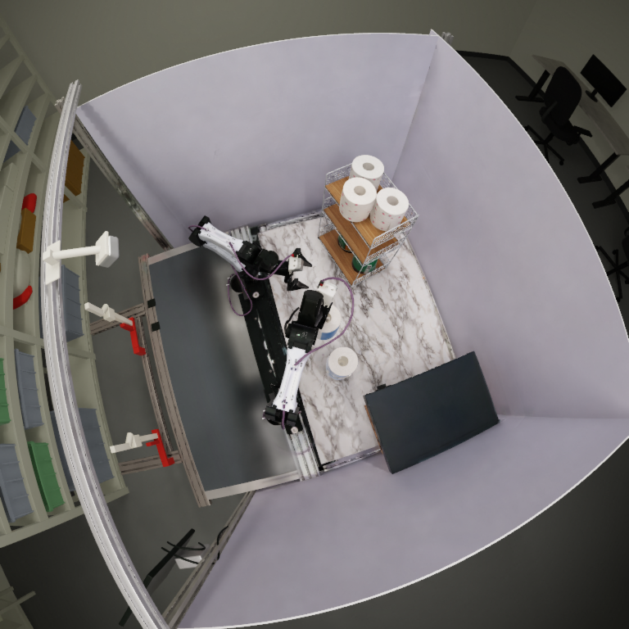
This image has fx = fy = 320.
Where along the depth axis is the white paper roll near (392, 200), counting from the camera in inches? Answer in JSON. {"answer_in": 40.0}
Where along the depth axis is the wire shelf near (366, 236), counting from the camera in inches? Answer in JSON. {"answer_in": 42.4}
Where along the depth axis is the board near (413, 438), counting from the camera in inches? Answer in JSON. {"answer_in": 39.4}
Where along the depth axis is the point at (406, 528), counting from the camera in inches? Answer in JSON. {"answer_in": 22.2}
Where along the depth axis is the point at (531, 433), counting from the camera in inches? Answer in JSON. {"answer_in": 30.2}
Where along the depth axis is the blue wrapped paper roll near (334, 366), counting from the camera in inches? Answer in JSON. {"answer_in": 46.3}
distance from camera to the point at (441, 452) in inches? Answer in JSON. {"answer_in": 38.8}
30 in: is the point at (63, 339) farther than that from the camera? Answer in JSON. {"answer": false}
